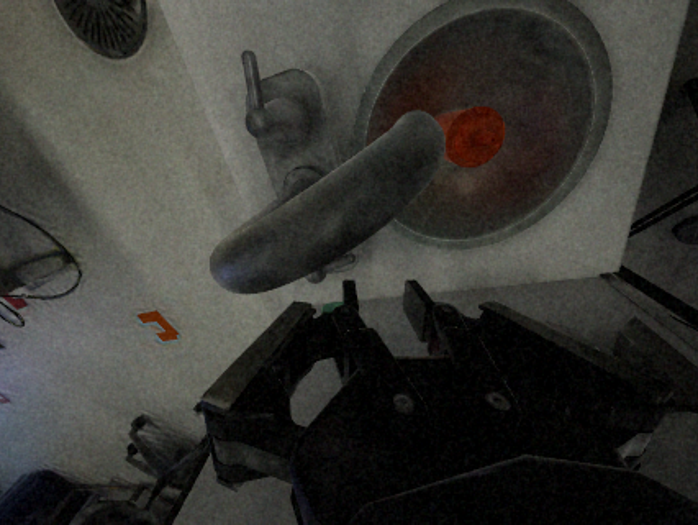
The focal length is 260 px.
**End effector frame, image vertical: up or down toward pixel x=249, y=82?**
Up.

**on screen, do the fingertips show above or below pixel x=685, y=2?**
Below.

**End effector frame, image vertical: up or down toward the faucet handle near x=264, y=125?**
Up.

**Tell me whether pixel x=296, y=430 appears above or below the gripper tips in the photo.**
Below.

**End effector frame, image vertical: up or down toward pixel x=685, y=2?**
Up.

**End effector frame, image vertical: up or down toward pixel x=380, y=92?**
Up.

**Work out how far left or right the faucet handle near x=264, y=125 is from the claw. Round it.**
Left: 7 centimeters.

